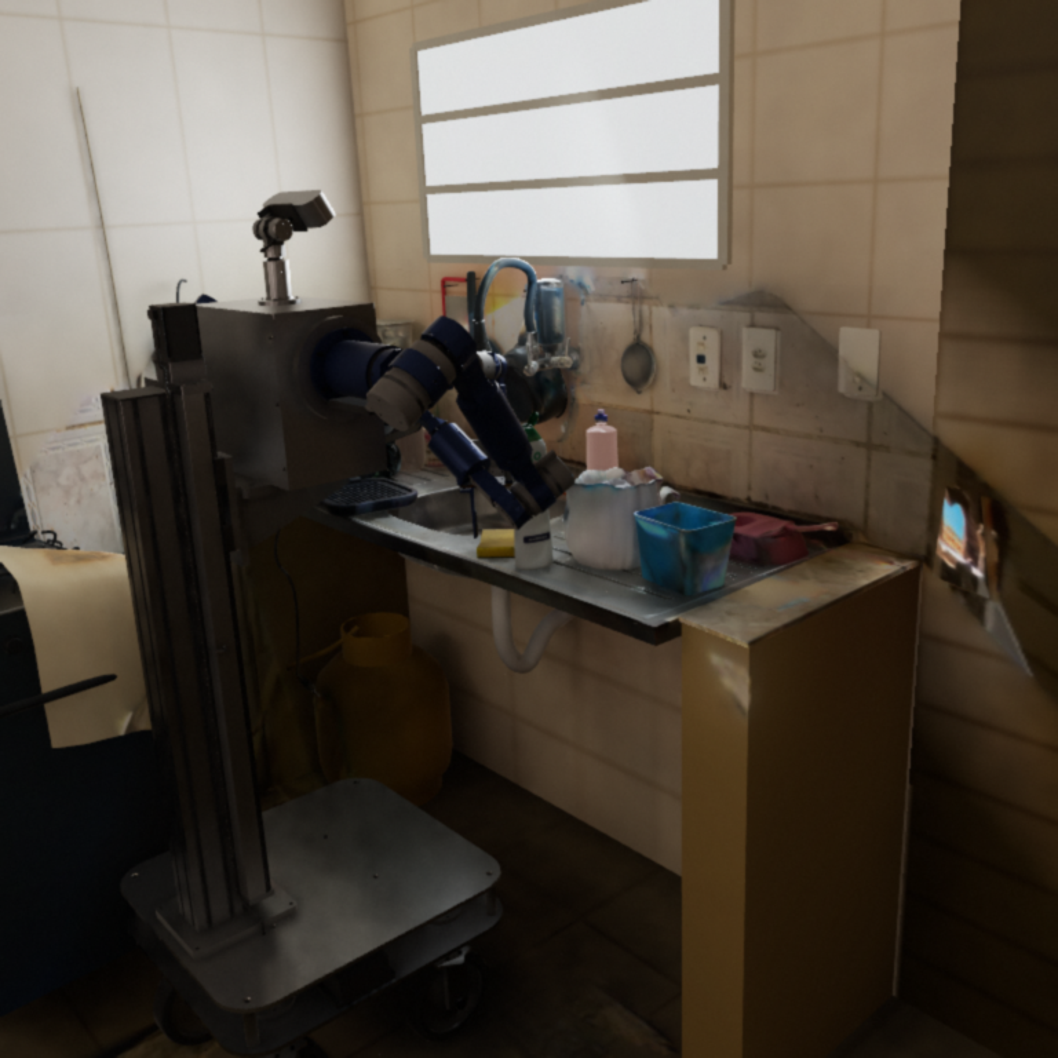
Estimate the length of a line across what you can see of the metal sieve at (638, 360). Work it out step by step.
Actual size ~ 9.9 cm
Edges: (638, 341), (638, 389)
Size in pixels = 389 - 341 = 48 px
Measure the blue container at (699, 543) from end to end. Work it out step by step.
Actual size ~ 15.4 cm
Edges: (638, 540), (728, 558)
Size in pixels = sqrt((728 - 638)**2 + (558 - 540)**2) = 92 px
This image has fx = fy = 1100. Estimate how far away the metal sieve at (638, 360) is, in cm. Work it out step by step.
Depth = focal length * actual size / size in pixels = 1100 * 9.9 / 48 = 226.9 cm
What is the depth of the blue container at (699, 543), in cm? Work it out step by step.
Depth = focal length * actual size / size in pixels = 1100 * 15.4 / 92 = 184.1 cm
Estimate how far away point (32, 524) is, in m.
2.45
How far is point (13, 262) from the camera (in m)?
2.33
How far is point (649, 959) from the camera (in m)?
2.28
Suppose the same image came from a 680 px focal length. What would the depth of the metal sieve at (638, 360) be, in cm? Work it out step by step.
Depth = focal length * actual size / size in pixels = 680 * 9.9 / 48 = 140.2 cm
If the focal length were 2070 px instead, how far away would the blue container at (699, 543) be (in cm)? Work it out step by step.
Depth = focal length * actual size / size in pixels = 2070 * 15.4 / 92 = 346.5 cm
